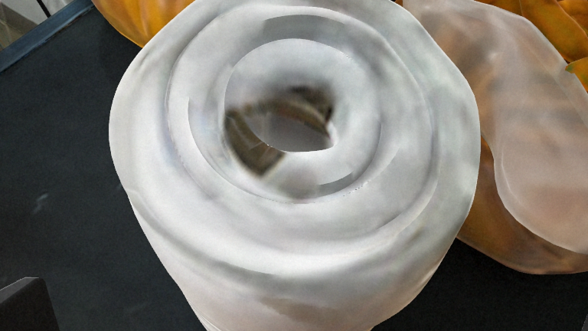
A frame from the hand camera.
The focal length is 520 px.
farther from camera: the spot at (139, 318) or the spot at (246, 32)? the spot at (139, 318)
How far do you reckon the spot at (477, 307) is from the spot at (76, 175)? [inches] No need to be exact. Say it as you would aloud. nine inches
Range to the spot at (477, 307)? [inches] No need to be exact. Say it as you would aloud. ten inches
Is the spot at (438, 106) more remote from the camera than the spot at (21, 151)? no
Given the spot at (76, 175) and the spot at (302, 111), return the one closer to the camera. the spot at (302, 111)
